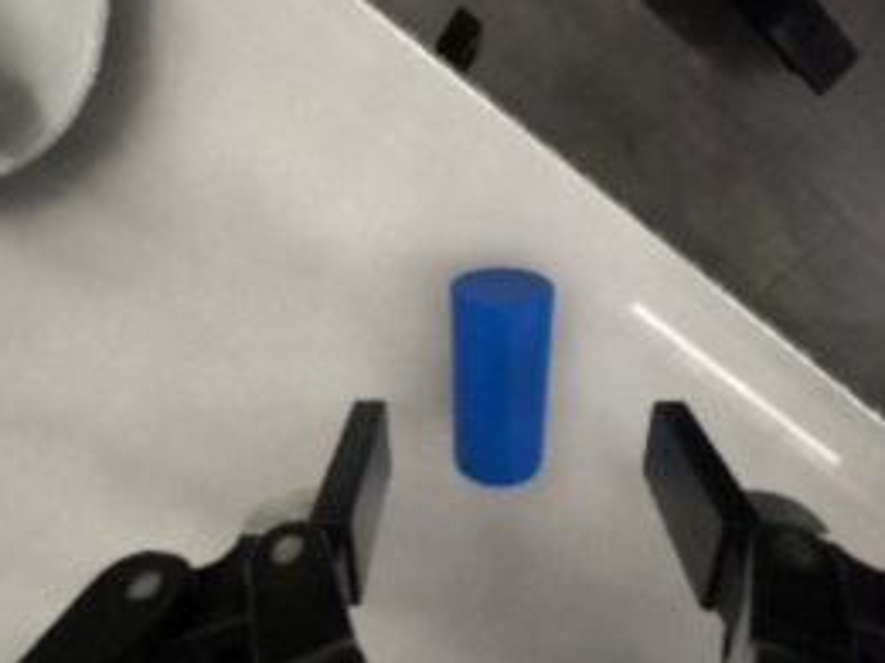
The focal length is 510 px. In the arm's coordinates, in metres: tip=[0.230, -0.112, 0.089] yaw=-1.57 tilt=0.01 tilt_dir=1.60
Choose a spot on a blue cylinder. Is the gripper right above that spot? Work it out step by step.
Blue cylinder: at (495, 392)
Going straight down, the gripper lands at: (512, 389)
Offset right in the image ≈ -0.005 m
Offset up in the image ≈ -0.001 m
Image right, in the arm's axes = (cos(yaw), sin(yaw)) = (cos(-1.57), sin(-1.57)) = (0.001, -1.000)
Image up, in the arm's axes = (-sin(yaw), cos(yaw)) = (1.000, 0.001)
Move = offset right · image right + offset up · image up = -0.005 · (0.001, -1.000) + (-0.001) · (1.000, 0.001) = (-0.001, 0.005) m
Target = tip + move = (0.230, -0.112) + (-0.001, 0.005) = (0.229, -0.107) m
Length of the move = √((-0.001)² + 0.005²) = 0.005 m
Lined up (within 0.02 m)? 0.005 < 0.02, so yes
